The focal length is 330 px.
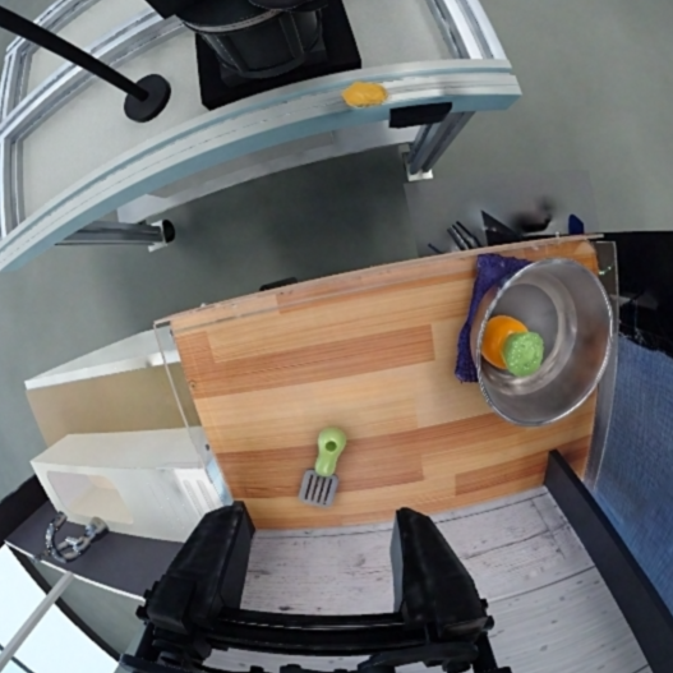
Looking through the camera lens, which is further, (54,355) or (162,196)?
(54,355)

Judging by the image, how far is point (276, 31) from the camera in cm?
15.1

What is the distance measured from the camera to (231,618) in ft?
0.21

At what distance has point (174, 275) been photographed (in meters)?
0.80

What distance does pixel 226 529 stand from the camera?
91 millimetres

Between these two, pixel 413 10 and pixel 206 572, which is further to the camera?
pixel 413 10

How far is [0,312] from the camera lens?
2.929 feet

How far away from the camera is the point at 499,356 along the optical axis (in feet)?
0.70

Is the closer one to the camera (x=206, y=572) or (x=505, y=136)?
(x=206, y=572)

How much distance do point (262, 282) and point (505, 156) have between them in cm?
68.4

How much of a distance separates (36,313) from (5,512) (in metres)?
0.88

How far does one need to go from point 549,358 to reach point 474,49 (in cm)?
28.5

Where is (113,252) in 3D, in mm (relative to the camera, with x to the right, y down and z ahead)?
(-649, -246, 798)

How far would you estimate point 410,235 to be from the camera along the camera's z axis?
73.6 centimetres

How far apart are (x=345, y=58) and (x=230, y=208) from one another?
2.009ft

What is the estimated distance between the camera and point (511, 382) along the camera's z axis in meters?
0.25

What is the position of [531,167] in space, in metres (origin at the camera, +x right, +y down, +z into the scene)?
(0.493, -0.424, 0.666)
